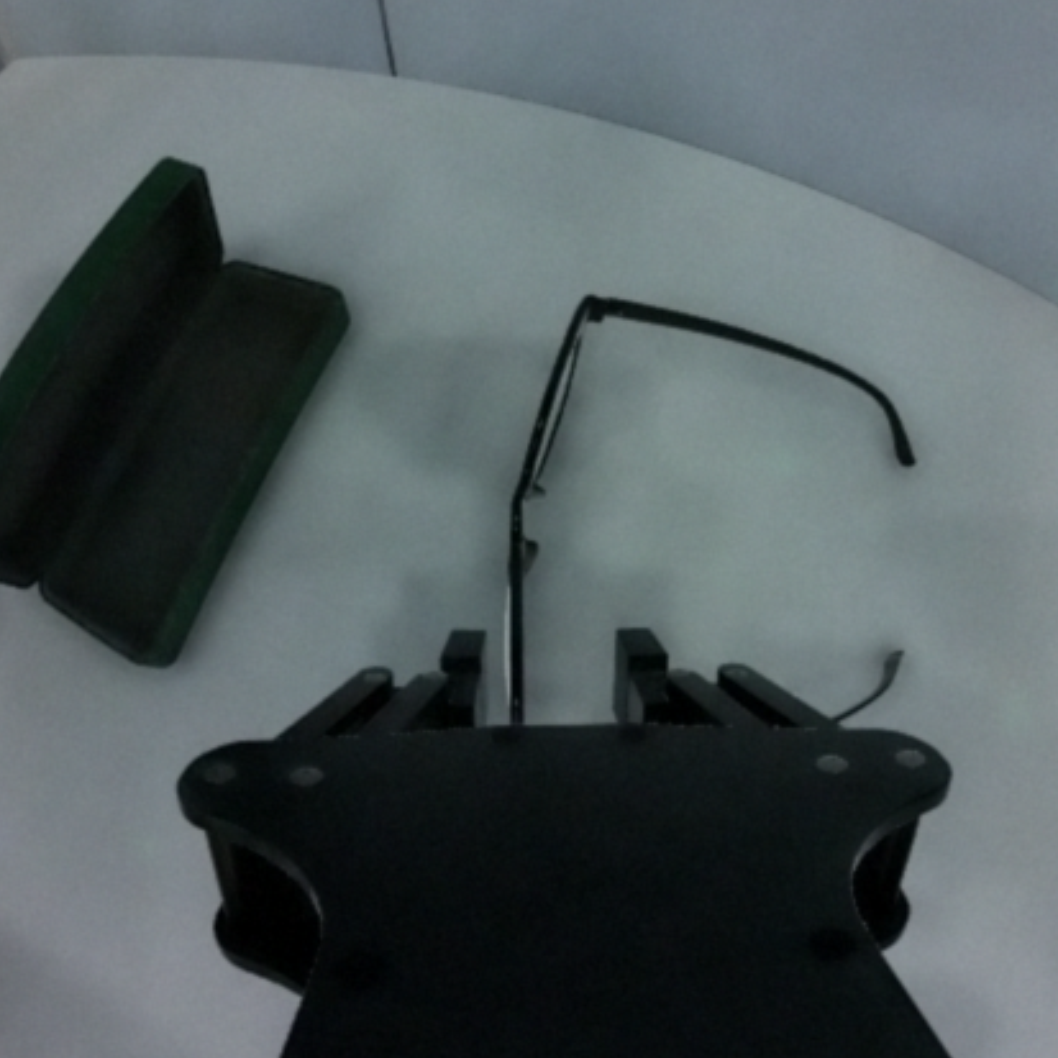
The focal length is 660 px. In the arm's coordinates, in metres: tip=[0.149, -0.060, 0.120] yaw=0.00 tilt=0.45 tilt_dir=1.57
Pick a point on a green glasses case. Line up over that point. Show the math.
Green glasses case: pixel (106, 477)
Where the gripper would land: (541, 691)
Error right in the image ≈ -0.168 m
Error up in the image ≈ 0.069 m
Image right, in the arm's axes = (cos(yaw), sin(yaw)) = (cos(0.00), sin(0.00)) = (1.000, 0.000)
Image up, in the arm's axes = (-sin(yaw), cos(yaw)) = (0.000, 1.000)
Move = error right · image right + error up · image up = -0.168 · (1.000, 0.000) + 0.069 · (0.000, 1.000) = (-0.168, 0.069) m
Goal = tip + move = (0.149, -0.060) + (-0.168, 0.069) = (-0.019, 0.009) m
Distance to move = √((-0.168)² + 0.069²) = 0.182 m
Lined up to begin with (within 0.02 m)? 0.182 ≥ 0.02, so no
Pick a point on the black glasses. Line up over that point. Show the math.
Black glasses: pixel (529, 549)
Where the gripper would land: (541, 691)
Error right in the image ≈ -0.004 m
Error up in the image ≈ 0.038 m
Image right, in the arm's axes = (cos(yaw), sin(yaw)) = (cos(0.00), sin(0.00)) = (1.000, 0.000)
Image up, in the arm's axes = (-sin(yaw), cos(yaw)) = (0.000, 1.000)
Move = error right · image right + error up · image up = -0.004 · (1.000, 0.000) + 0.038 · (0.000, 1.000) = (-0.004, 0.038) m
Goal = tip + move = (0.149, -0.060) + (-0.004, 0.038) = (0.145, -0.022) m
Distance to move = √((-0.004)² + 0.038²) = 0.038 m
Lined up to begin with (within 0.02 m)? 0.038 ≥ 0.02, so no
